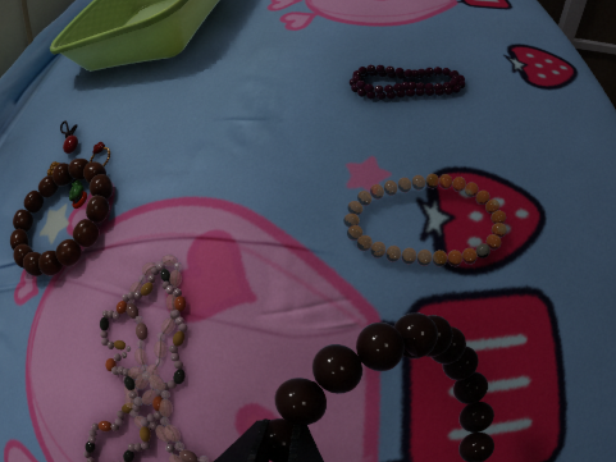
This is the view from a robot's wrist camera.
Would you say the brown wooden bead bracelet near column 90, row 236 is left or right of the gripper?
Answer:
Left, no doubt.
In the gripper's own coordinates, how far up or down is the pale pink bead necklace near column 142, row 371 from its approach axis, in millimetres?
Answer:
The TCP, moving up or down in the gripper's own frame to center on the pale pink bead necklace near column 142, row 371, needs to go 40 mm down.
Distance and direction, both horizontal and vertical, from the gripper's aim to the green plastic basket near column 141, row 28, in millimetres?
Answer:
Go 145 mm to the left and 192 mm up.
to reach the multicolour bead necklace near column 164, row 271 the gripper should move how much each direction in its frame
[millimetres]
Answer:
Move 76 mm to the left, 7 mm up and 111 mm forward.
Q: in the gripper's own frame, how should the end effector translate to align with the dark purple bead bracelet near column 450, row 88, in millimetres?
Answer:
Slide 96 mm to the right and 121 mm up.
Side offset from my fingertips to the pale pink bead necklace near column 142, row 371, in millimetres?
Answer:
Should be 80 mm to the left.
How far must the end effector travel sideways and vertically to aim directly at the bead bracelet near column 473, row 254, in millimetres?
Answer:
Just 80 mm to the right and 20 mm up.
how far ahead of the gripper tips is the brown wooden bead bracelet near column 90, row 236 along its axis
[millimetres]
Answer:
124 mm along the approach axis.
